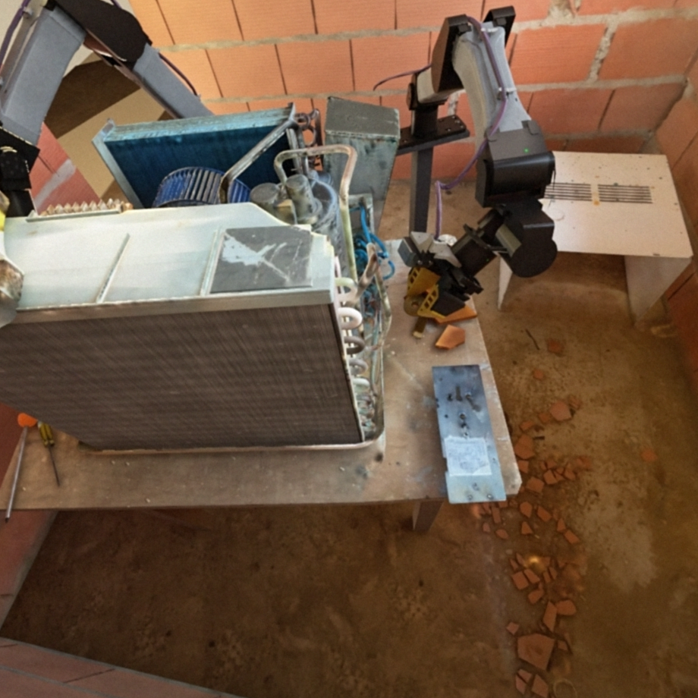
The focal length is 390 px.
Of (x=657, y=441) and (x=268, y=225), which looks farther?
(x=657, y=441)

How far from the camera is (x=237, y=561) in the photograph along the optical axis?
45.06 inches

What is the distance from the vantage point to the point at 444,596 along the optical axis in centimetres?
105.7

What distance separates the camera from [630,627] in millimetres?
991

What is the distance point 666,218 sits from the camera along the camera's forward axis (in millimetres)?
1210

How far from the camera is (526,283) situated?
156.9 centimetres

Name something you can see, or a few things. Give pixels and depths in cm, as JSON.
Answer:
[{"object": "metal bracket plate", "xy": [456, 394], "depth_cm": 56.8}, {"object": "compressor", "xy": [299, 205], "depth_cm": 43.1}]

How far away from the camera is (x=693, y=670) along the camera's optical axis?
0.941 m

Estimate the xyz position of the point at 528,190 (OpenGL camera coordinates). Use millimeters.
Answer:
(234, 208, -511)

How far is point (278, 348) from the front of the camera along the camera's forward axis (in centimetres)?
34.7

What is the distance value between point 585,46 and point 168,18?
1553 mm

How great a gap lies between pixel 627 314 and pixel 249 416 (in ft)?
4.972

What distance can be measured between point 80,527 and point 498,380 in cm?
145.1

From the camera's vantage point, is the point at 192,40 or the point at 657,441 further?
the point at 192,40

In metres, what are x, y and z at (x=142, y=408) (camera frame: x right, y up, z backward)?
(-0.248, -0.071, -0.465)

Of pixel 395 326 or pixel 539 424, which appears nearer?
pixel 395 326

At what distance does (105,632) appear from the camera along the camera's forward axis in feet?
3.549

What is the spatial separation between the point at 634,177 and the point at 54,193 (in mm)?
1864
